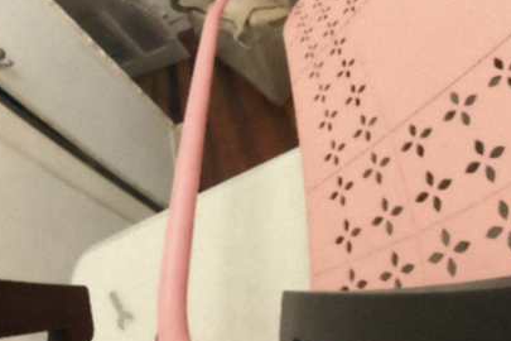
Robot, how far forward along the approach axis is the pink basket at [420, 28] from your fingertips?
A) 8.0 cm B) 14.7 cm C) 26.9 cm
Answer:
A) 8.0 cm
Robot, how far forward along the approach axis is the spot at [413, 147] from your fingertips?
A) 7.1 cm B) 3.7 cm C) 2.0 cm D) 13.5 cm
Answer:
A) 7.1 cm
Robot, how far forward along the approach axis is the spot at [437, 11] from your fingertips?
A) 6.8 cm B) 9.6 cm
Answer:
A) 6.8 cm
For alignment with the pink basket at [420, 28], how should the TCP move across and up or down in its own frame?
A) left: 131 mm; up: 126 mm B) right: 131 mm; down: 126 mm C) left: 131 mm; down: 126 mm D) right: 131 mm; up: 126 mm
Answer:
D) right: 131 mm; up: 126 mm
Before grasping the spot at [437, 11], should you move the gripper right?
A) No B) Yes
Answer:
B) Yes
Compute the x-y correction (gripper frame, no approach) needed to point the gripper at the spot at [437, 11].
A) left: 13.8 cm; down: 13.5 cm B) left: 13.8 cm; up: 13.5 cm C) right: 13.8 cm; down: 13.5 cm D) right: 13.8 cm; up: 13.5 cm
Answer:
D) right: 13.8 cm; up: 13.5 cm
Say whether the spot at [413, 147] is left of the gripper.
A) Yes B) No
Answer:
B) No
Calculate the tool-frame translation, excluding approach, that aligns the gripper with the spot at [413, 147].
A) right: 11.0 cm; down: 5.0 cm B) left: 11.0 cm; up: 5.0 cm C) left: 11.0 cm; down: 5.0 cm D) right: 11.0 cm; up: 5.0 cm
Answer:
D) right: 11.0 cm; up: 5.0 cm
